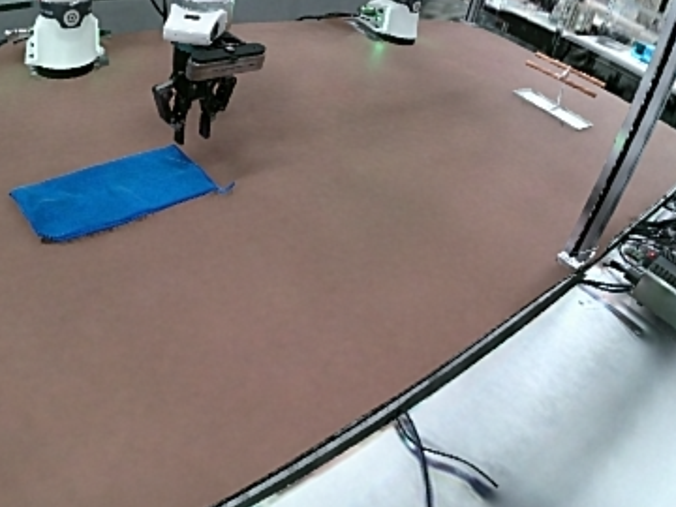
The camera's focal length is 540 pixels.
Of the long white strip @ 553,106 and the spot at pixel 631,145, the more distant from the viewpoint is the long white strip @ 553,106.
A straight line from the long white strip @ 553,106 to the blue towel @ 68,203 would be 1.32 m long.
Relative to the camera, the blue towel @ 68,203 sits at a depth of 0.70 m.
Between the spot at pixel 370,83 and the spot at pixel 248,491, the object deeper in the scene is the spot at pixel 370,83.
